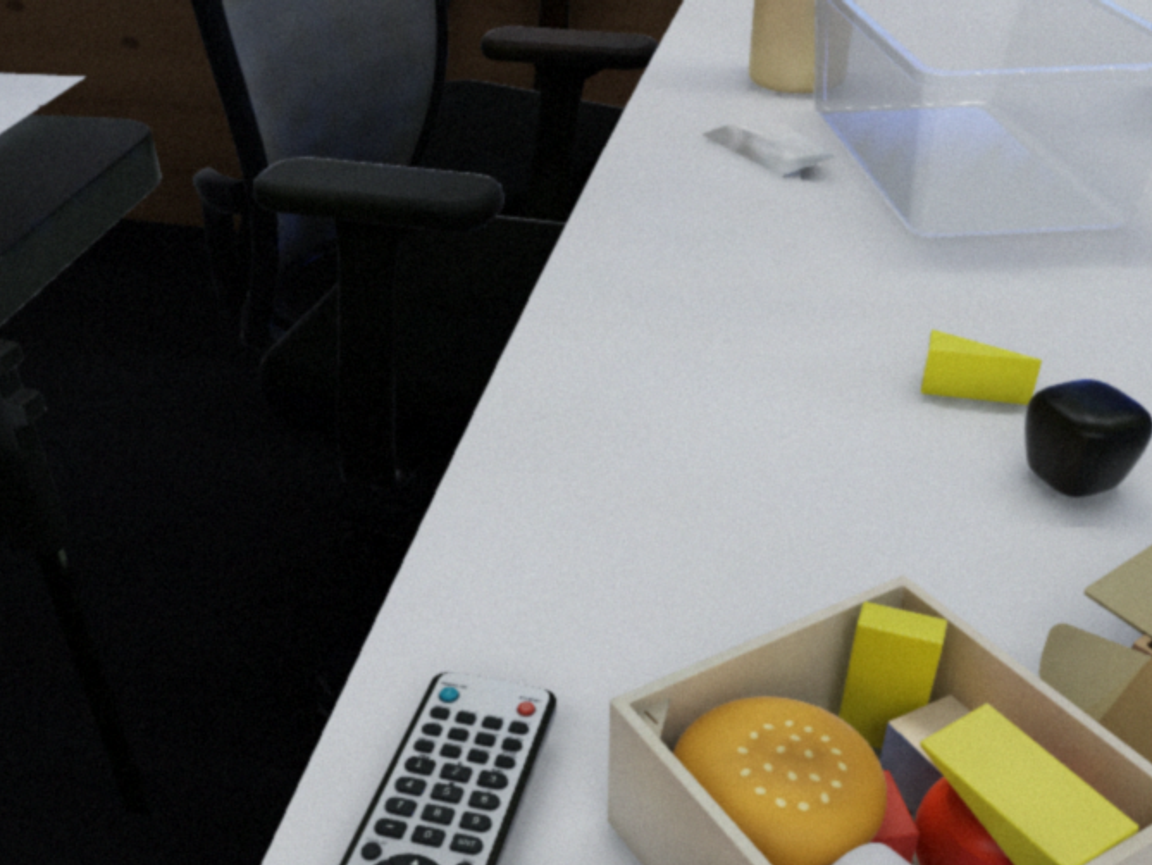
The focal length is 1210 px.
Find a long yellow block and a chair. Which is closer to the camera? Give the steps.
Long yellow block: pixel (1065, 819), depth ≈ 36.1 cm
Chair: pixel (359, 369), depth ≈ 110.5 cm
Compare the depths: 36.1 < 110.5
Closer: long yellow block
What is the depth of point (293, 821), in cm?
44.5
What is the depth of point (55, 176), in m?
0.552
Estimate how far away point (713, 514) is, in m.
0.594
